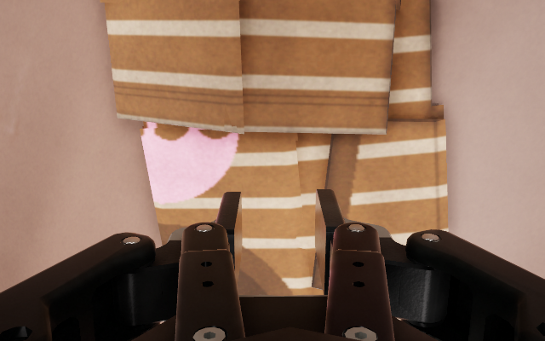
Question: Between pixel (181, 76) and pixel (25, 206), what's closest to the camera?
Answer: pixel (181, 76)

Question: In terms of depth, which comes first from the camera: pixel (417, 240) or pixel (194, 118)?
Answer: pixel (417, 240)

Question: Give me the depth of pixel (396, 285). (in cm) No need to be exact. Number only.
Answer: 14

Question: What's the depth of pixel (243, 13) in this frame (cm)? No need to be exact. Number only.
Answer: 26

Question: What depth would a depth sensor at the camera report for pixel (267, 40) (cm)? No need to be exact. Number only.
Answer: 27

Question: Not the pixel distance, the real one: how far is pixel (417, 240) from pixel (25, 206) (cm)? No need to be exact. Number only.
Answer: 31

